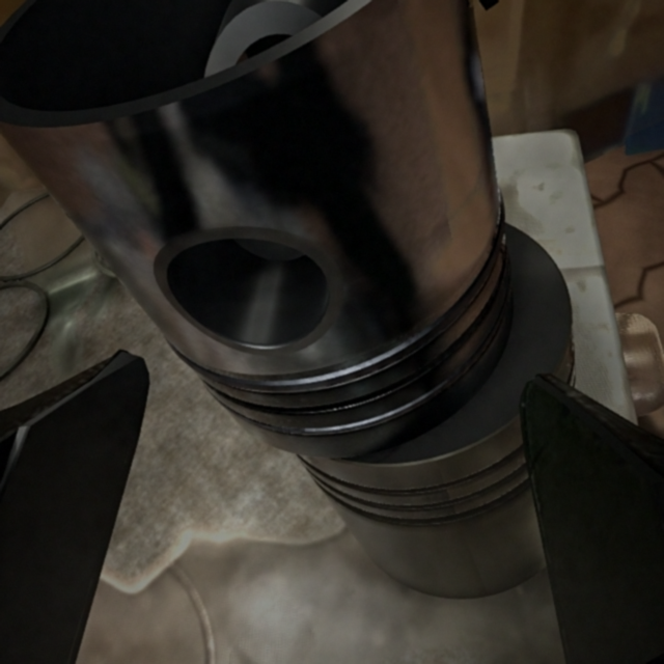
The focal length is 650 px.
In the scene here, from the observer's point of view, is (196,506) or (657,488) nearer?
(657,488)

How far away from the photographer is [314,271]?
0.156m

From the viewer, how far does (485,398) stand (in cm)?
18.7

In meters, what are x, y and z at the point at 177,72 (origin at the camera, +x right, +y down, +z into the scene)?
(-0.046, -0.077, 0.192)

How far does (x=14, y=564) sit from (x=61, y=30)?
0.131 metres

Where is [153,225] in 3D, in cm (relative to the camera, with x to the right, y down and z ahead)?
(-3.4, -2.0, 12.2)

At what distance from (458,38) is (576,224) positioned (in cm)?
28.2

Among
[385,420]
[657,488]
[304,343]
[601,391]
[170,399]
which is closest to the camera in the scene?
[657,488]

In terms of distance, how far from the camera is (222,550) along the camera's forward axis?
318mm

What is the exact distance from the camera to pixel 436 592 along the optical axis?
26.9 centimetres

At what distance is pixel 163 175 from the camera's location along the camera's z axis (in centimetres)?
11.1

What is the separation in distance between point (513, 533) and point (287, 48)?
0.611ft

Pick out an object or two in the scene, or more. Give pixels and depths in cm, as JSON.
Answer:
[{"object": "flat blue box", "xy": [642, 137], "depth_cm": 102.5}, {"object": "dark grey piston ring", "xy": [80, 239], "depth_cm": 52.6}]

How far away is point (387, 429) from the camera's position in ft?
0.583

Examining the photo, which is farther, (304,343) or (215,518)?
(215,518)

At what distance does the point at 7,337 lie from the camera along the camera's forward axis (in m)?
0.478

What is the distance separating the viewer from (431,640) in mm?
265

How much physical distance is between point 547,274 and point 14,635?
6.84 inches
